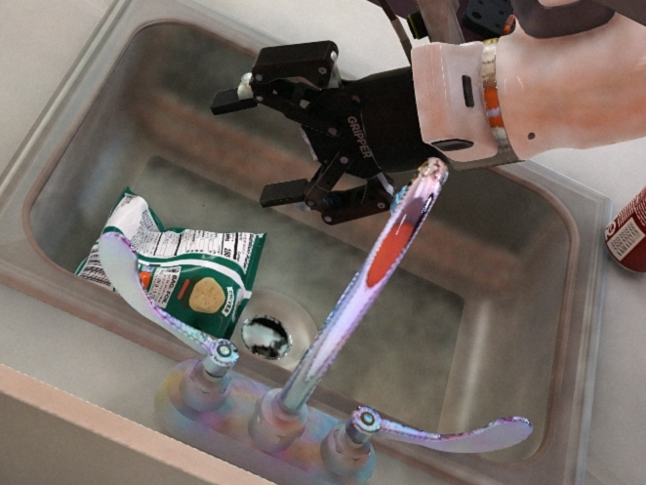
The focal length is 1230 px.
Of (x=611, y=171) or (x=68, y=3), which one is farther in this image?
(x=611, y=171)

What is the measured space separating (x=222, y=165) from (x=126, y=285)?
0.370 meters

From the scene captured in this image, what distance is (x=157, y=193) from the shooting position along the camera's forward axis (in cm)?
108.6

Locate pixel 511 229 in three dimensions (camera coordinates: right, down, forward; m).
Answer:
(0.175, -0.012, 1.137)

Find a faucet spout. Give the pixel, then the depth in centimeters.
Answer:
(424, 182), 68.1 centimeters

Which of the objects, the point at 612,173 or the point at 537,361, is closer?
the point at 537,361

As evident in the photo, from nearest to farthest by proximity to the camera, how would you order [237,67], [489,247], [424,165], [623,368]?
1. [424,165]
2. [623,368]
3. [237,67]
4. [489,247]

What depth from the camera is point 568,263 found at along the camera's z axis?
1.058 m

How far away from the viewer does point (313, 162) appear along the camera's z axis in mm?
1135

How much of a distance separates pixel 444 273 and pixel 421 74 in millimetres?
393

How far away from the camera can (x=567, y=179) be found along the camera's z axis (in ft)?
3.681

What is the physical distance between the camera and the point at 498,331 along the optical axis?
1117mm

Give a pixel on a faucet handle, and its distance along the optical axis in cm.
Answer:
(517, 427), 78.5 cm

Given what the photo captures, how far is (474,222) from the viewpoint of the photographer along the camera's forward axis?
1.142 m

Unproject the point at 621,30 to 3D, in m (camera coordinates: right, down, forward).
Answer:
(0.192, -0.136, 0.789)

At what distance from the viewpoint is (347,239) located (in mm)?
1137

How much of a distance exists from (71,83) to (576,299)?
450 millimetres

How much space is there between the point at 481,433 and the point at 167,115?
47.8 cm

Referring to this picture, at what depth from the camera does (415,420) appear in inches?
40.80
